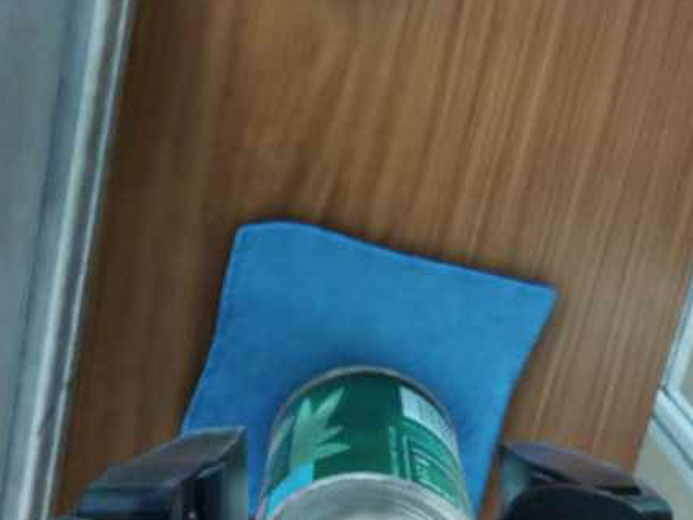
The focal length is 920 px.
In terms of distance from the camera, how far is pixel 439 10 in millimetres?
293

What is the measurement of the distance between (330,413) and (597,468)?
0.14 meters

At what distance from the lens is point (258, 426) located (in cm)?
32.2

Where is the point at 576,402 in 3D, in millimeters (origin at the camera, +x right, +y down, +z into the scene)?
(82, 50, 325)

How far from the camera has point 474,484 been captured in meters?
0.33

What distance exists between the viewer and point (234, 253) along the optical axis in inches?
12.11

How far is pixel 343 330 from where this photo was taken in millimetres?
313

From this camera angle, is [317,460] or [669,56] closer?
[317,460]

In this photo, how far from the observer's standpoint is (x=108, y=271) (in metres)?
0.32

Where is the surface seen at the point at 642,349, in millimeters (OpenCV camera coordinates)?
(104, 31, 320)

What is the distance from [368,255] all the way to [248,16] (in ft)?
0.29

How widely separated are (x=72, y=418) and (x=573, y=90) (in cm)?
20.7

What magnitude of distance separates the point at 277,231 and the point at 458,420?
91 mm

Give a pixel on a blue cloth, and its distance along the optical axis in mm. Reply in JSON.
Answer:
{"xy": [404, 301], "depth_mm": 310}

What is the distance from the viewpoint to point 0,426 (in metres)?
0.28

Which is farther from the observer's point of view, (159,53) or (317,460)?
(159,53)

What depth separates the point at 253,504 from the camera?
329 millimetres
